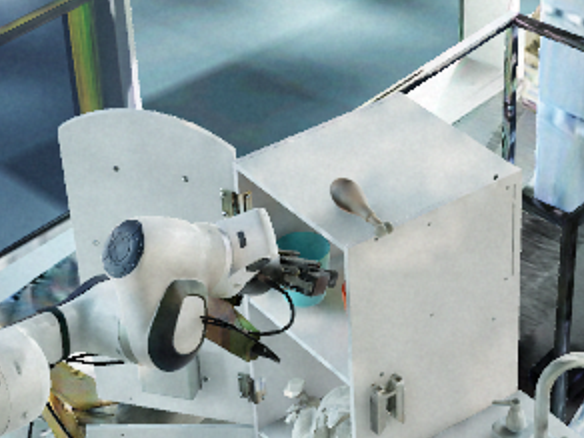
| the point at column 33, row 353 range from camera | 205 centimeters |
| the point at column 163, row 351 range from camera | 217 centimeters |
| the point at column 277, row 373 range from camera | 271 centimeters |
| the point at column 421, row 237 range from camera | 238 centimeters |
| the point at column 379, row 385 range from camera | 246 centimeters |
| the point at column 471, row 371 range from camera | 256 centimeters |
| the point at column 379, row 385 to the point at column 277, row 373 dist | 28 centimeters |
| camera-to-point at column 113, row 353 distance | 223 centimeters |
